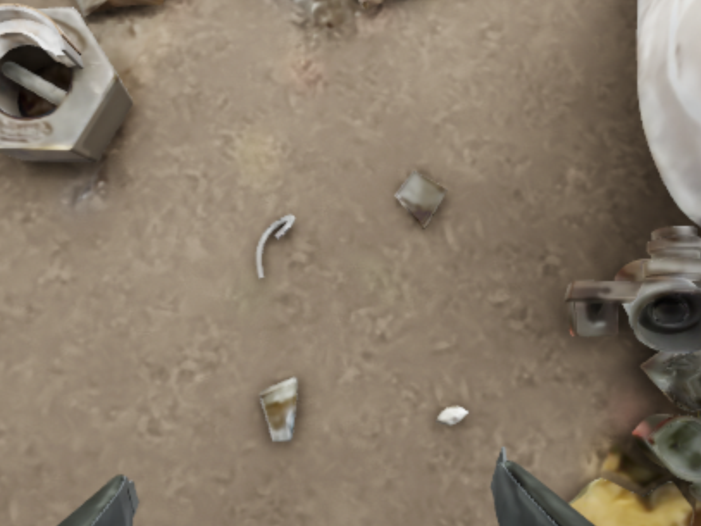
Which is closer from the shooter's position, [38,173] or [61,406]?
[61,406]

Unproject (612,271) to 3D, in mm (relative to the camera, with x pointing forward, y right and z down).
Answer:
(431, 291, 10)

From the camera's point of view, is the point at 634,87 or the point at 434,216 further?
the point at 634,87

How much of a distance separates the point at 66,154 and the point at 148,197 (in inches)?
3.33

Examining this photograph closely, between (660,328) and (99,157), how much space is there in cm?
60.0

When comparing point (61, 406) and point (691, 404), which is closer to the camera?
point (61, 406)

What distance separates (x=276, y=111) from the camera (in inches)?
16.34

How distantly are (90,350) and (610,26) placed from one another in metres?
0.707

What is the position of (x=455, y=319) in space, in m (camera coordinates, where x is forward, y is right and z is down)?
(0.407, 0.112, 0.063)

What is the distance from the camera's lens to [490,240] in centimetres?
42.1

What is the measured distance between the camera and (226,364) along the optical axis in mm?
377

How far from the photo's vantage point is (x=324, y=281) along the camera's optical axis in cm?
39.8

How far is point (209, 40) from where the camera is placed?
1.368 ft

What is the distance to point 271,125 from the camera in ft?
1.353

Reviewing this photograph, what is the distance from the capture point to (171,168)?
39.5 cm

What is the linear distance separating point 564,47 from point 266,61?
1.164 ft

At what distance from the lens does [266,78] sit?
1.373ft
